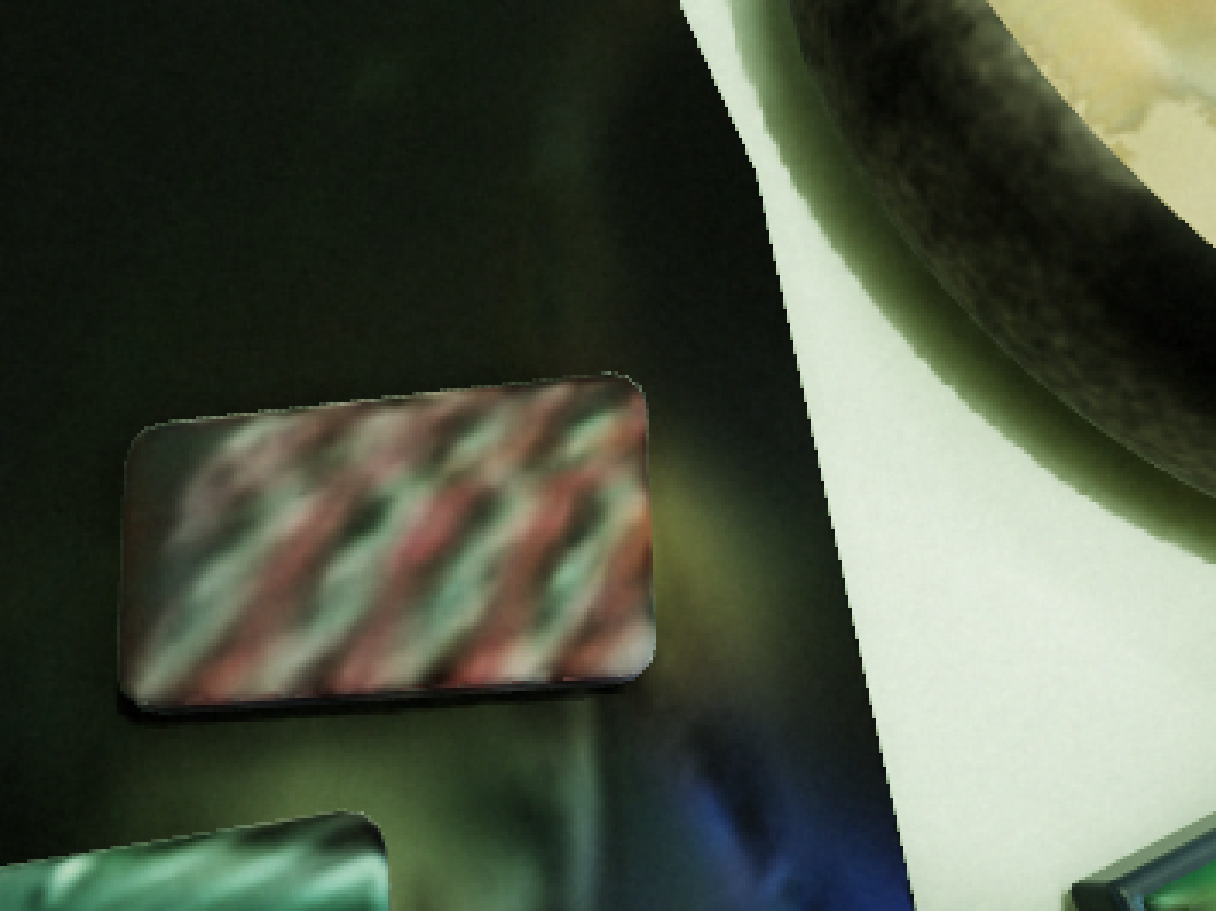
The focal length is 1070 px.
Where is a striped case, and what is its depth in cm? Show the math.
Position in the image: (537, 562)
Opposite edges: (121, 561), (652, 526)
Size in the image = √((652 - 121)² + (561 - 526)²) = 532 px
Physical size ≈ 10.5 cm
Distance from the camera = focal length · physical size / size in the image = 1070 · 10.5 / 532 = 21.1 cm
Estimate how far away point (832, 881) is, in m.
0.223
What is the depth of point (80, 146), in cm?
25.1
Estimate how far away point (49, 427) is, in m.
0.222
